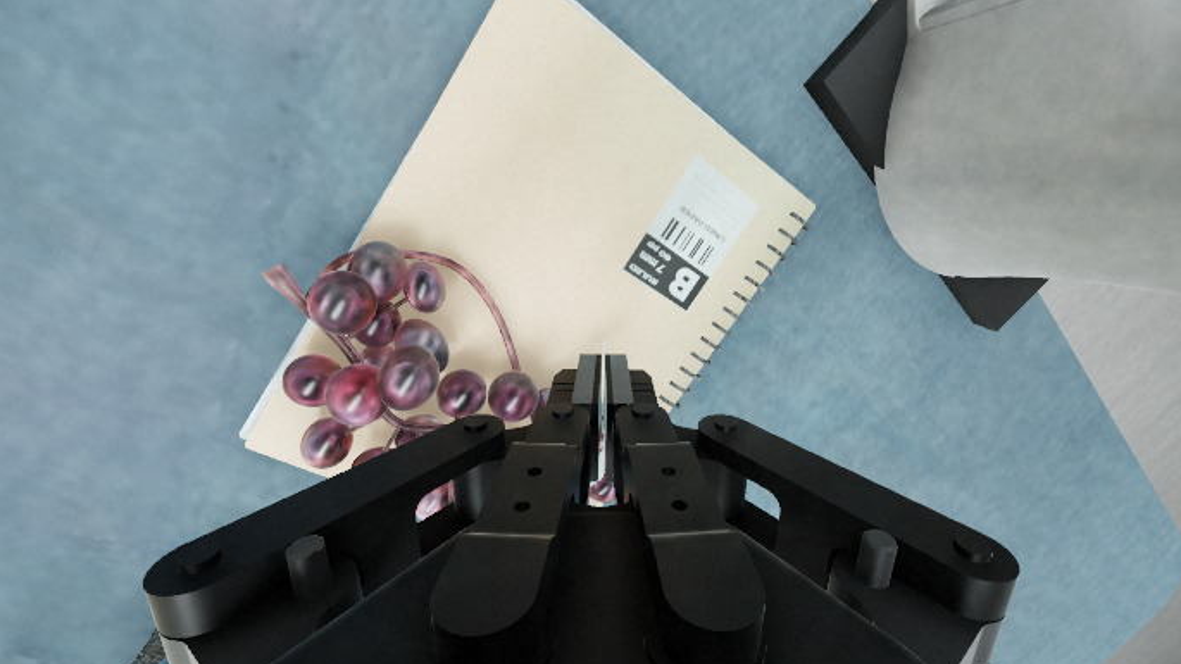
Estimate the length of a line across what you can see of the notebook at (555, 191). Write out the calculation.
True size ≈ 14.9 cm
Edges: (436, 103), (733, 322)
Size in the image = √((733 - 436)² + (322 - 103)²) = 369 px
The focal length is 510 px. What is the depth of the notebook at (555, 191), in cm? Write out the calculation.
Depth = focal length × true size / size in the image = 510 × 14.9 / 369 = 20.6 cm
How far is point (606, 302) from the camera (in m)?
0.216
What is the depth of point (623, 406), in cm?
11.9
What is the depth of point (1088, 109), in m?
0.153
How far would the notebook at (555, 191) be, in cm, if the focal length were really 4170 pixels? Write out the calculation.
Depth = focal length × true size / size in the image = 4170 × 14.9 / 369 = 168.4 cm
